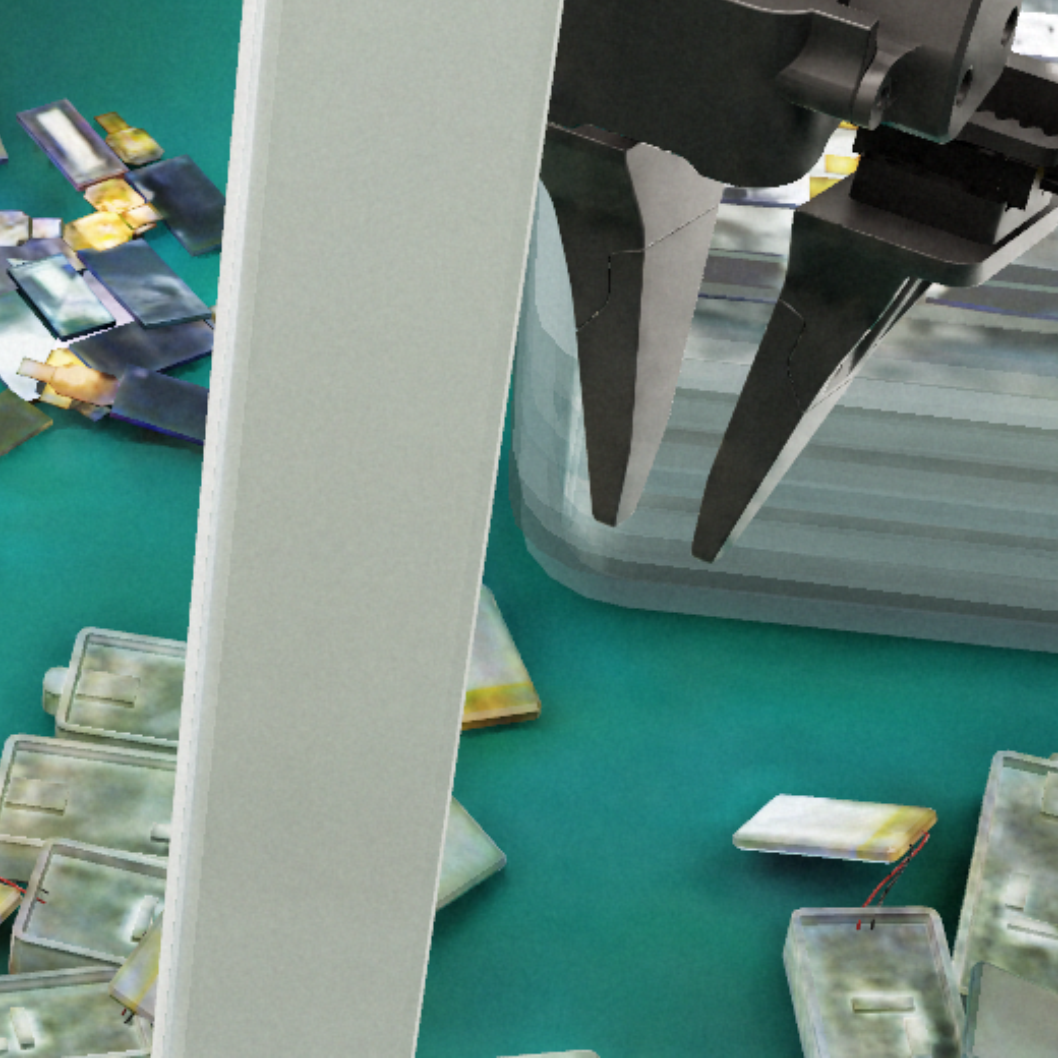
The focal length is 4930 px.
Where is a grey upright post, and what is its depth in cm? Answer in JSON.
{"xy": [391, 387], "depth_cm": 64.6}
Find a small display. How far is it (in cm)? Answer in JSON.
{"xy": [43, 291], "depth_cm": 94.7}
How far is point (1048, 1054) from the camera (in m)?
0.801
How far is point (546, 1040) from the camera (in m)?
0.817
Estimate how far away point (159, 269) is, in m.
0.955
